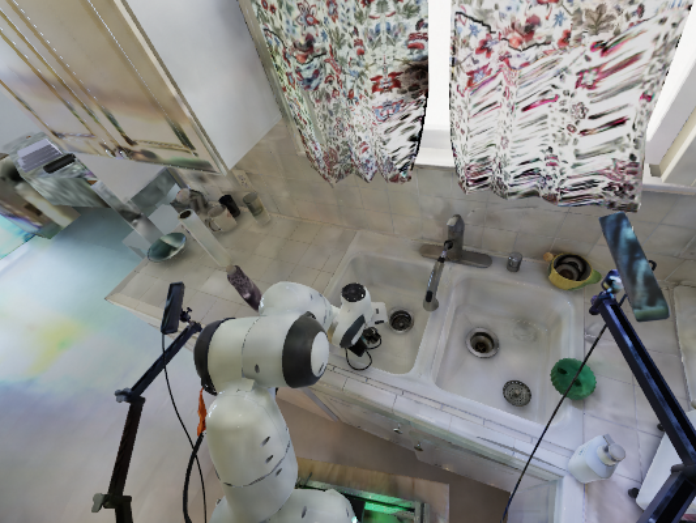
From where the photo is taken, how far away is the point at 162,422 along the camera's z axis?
6.478ft

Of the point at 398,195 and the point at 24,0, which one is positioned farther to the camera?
the point at 398,195

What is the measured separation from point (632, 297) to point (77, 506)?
8.564ft

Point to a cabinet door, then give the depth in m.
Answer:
(41, 81), 0.904 m

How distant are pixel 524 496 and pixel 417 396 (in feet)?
2.135

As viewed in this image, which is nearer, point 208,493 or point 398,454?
point 398,454

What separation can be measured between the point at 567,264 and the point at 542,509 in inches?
28.18

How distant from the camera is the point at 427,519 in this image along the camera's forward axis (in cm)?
78.5

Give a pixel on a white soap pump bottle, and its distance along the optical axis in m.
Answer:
(594,468), 0.575 m

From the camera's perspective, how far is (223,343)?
493mm

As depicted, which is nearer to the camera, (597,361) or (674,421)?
(674,421)

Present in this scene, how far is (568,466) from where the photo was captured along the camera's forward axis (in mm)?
679

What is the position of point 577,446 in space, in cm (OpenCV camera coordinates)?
(55.5, 44.3, 70.3)

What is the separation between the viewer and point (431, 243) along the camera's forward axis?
3.882 feet

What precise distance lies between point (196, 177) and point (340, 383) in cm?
119.6

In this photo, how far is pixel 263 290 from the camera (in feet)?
4.043

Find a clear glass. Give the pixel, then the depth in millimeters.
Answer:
[253,205], 1397 millimeters

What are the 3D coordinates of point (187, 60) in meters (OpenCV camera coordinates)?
(-0.355, -0.451, 0.734)

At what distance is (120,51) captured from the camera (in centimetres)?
68.8

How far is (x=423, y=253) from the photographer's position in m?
1.155
